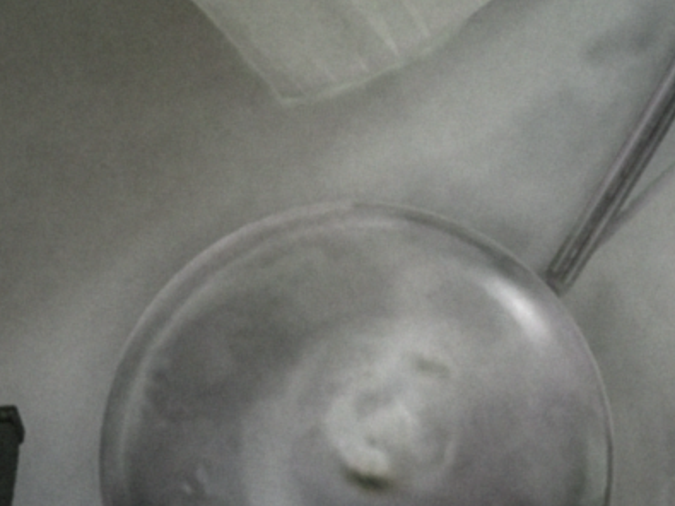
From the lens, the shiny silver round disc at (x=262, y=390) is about thirteen centimetres away.
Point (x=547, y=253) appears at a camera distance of fifteen centimetres.
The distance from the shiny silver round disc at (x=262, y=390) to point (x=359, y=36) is five centimetres.
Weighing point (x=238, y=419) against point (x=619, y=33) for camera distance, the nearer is point (x=238, y=419).
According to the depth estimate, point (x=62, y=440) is fifteen centimetres from the camera.
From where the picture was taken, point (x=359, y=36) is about fourteen centimetres away.
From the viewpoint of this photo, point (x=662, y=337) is fifteen centimetres away.
